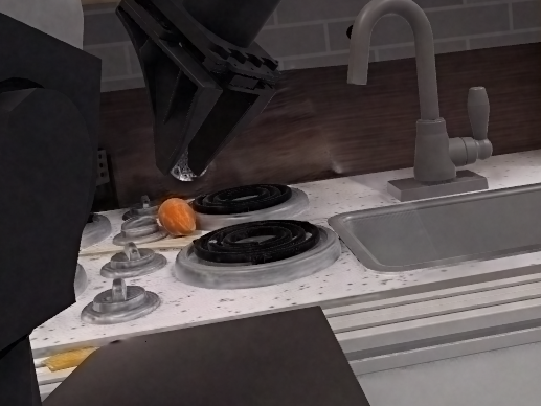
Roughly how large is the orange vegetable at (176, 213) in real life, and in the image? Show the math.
Physical size ≈ 3.8 cm
Opposite edges: (176, 197), (176, 235)
Size in the image = 235 - 197 = 38 px
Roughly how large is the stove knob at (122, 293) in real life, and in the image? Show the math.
Physical size ≈ 3.5 cm
Opposite edges: (93, 299), (145, 289)
Size in the image = √((145 - 93)² + (299 - 289)²) = 53 px
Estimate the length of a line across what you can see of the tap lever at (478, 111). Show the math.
Physical size ≈ 5.6 cm
Opposite edges: (478, 86), (478, 141)
Size in the image = 141 - 86 = 55 px
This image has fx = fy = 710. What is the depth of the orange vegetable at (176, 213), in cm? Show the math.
Distance from the camera = focal length × physical size / size in the image = 710 × 3.8 / 38 = 71.0 cm
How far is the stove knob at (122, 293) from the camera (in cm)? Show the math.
Distance from the camera = focal length × physical size / size in the image = 710 × 3.5 / 53 = 46.9 cm
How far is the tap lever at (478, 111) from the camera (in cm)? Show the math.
Distance from the camera = focal length × physical size / size in the image = 710 × 5.6 / 55 = 72.3 cm
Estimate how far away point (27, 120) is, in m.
0.175
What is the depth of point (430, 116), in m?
0.715
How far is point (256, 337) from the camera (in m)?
0.343
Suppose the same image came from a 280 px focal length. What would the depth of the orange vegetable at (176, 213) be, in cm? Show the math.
Distance from the camera = focal length × physical size / size in the image = 280 × 3.8 / 38 = 28.0 cm
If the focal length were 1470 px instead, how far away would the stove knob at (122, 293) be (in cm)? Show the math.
Distance from the camera = focal length × physical size / size in the image = 1470 × 3.5 / 53 = 97.1 cm
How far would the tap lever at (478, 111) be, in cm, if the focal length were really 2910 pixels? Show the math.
Distance from the camera = focal length × physical size / size in the image = 2910 × 5.6 / 55 = 296.3 cm
